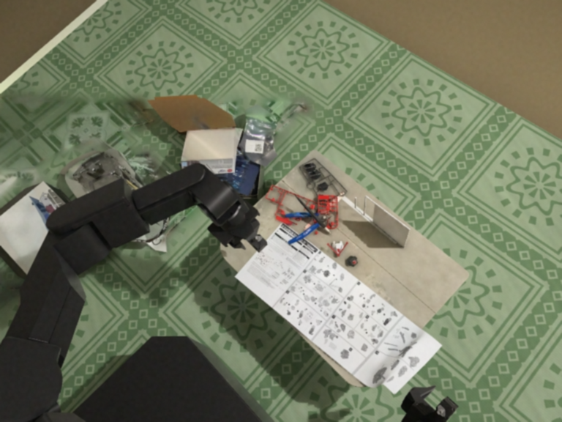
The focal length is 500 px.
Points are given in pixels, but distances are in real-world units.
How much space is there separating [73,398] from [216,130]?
881 millimetres

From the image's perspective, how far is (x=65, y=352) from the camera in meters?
0.796

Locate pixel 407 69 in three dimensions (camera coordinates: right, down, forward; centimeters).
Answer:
(42.5, -47.7, 169.3)

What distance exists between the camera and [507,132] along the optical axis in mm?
1556

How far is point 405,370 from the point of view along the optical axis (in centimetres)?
108.1

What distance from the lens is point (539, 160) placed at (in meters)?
1.507

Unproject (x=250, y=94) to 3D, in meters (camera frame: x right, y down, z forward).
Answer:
(-0.105, -0.400, 1.733)

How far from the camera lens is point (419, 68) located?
1688 mm

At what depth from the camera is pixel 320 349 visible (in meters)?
1.154

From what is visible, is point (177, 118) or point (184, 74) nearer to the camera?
point (177, 118)

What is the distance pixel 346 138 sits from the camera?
1.620 meters

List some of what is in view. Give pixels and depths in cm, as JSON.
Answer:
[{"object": "white panel", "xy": [388, 226], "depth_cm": 118.7}, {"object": "model kit box", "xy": [221, 160], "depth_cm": 140.0}, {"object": "red parts runner", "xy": [285, 220], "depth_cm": 128.3}, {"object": "dark grey parts runner", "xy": [317, 174], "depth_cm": 131.1}, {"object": "plastic bag", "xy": [260, 126], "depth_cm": 157.5}, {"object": "instruction manual", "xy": [334, 292], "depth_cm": 119.7}]

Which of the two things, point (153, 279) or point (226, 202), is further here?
point (153, 279)

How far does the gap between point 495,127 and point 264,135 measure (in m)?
0.721

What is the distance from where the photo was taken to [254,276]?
4.066 feet

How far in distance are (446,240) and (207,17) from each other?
3.920 ft

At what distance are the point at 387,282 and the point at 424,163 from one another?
513 millimetres

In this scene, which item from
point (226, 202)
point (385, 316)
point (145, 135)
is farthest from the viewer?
point (145, 135)
